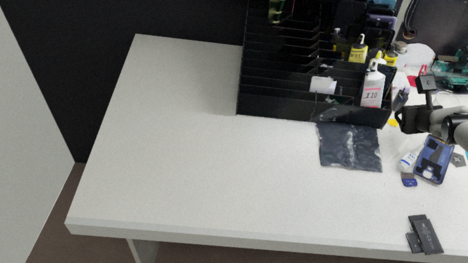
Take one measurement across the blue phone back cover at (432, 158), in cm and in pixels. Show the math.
Physical size ≈ 7.7 cm
Edge pixels: (420, 153), (448, 165)
Size in pixels = √((448 − 420)² + (165 − 153)²) = 30 px
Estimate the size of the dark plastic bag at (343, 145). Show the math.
Physical size ≈ 16.1 cm
Edge pixels: (320, 143), (379, 150)
Size in pixels = √((379 − 320)² + (150 − 143)²) = 59 px
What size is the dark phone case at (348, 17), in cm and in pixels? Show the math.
Physical size ≈ 10.1 cm
Edge pixels: (344, 35), (352, 0)
Size in pixels = √((352 − 344)² + (35 − 0)²) = 36 px
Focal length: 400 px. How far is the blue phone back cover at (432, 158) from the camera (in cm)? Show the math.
Depth = focal length × physical size ÷ size in pixels = 400 × 7.7 ÷ 30 = 102.7 cm
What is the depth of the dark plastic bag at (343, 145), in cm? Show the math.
Depth = focal length × physical size ÷ size in pixels = 400 × 16.1 ÷ 59 = 109.2 cm
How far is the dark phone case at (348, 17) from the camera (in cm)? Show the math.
Depth = focal length × physical size ÷ size in pixels = 400 × 10.1 ÷ 36 = 112.2 cm
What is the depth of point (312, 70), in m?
1.070
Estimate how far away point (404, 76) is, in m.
1.216
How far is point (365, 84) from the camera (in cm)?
100.2
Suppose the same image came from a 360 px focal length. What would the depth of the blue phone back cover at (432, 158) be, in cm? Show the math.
Depth = focal length × physical size ÷ size in pixels = 360 × 7.7 ÷ 30 = 92.4 cm
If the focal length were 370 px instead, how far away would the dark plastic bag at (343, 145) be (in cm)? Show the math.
Depth = focal length × physical size ÷ size in pixels = 370 × 16.1 ÷ 59 = 101.0 cm
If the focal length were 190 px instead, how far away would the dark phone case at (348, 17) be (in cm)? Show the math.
Depth = focal length × physical size ÷ size in pixels = 190 × 10.1 ÷ 36 = 53.3 cm
